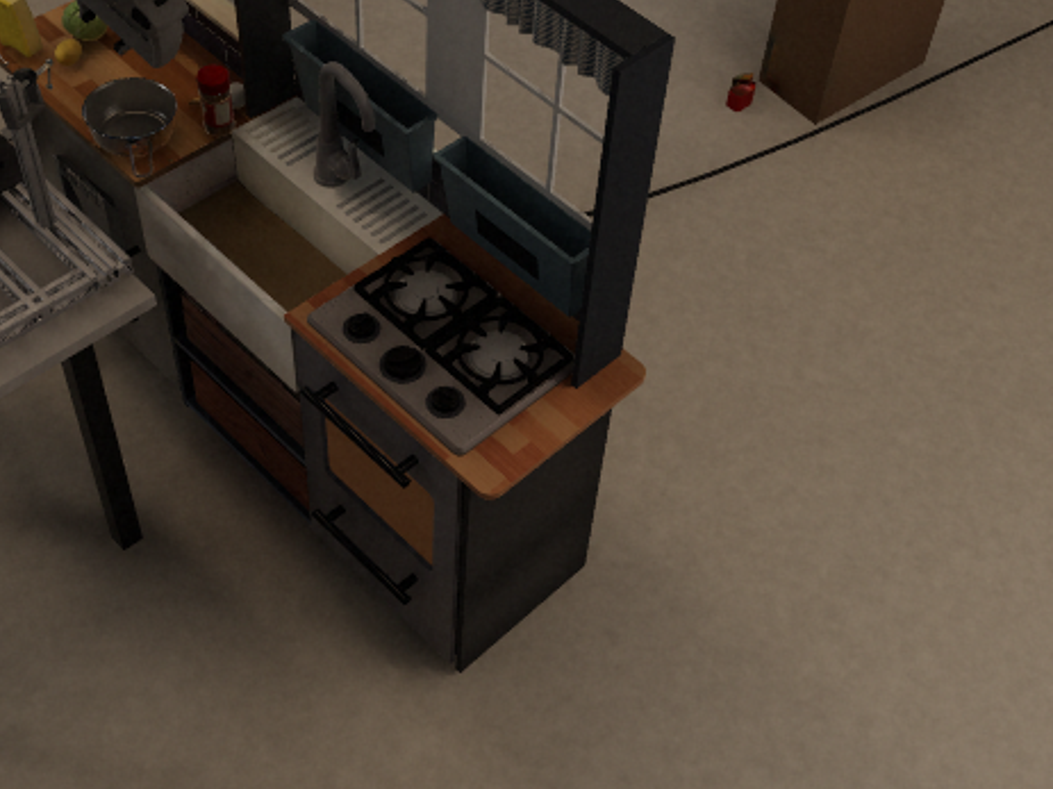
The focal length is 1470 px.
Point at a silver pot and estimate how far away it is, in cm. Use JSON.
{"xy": [148, 110], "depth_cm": 211.4}
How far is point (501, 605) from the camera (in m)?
2.129
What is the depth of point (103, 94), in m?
2.075
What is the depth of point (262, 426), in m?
2.251
